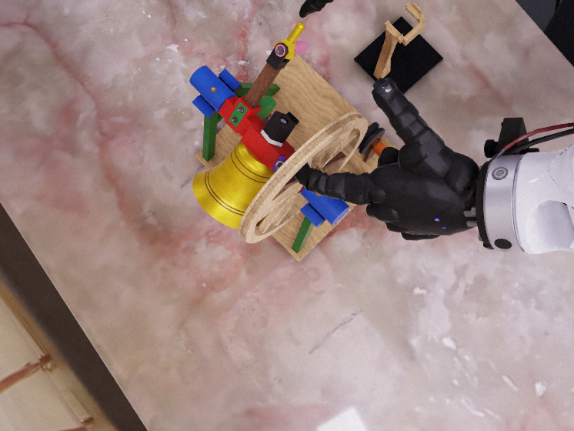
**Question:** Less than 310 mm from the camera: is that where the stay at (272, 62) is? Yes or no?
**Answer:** no

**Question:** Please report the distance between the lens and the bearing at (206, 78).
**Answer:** 708 mm

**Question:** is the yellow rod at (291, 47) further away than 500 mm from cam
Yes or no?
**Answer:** yes

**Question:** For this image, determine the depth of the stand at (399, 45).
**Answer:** 830 mm

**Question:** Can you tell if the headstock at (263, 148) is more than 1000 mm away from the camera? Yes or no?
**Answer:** no

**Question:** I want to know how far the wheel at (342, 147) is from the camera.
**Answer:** 700 mm

